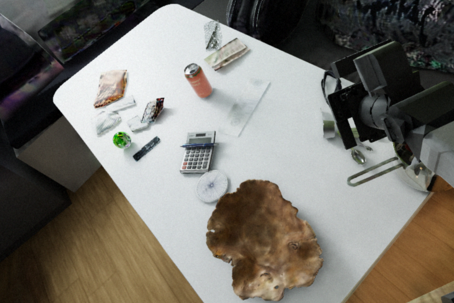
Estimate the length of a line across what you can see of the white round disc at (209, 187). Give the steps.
True size: about 10.1 cm
Edge pixels: (199, 198), (224, 173)
Size in pixels = sqrt((224 - 199)^2 + (198 - 173)^2) = 35 px
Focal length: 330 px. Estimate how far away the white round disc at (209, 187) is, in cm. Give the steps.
Distance from the camera = focal length * true size / size in pixels = 330 * 10.1 / 35 = 95.2 cm
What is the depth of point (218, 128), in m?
1.10
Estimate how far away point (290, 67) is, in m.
1.16
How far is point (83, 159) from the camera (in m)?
2.12
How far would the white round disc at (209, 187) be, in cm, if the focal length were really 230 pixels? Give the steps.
Distance from the camera = focal length * true size / size in pixels = 230 * 10.1 / 35 = 66.4 cm
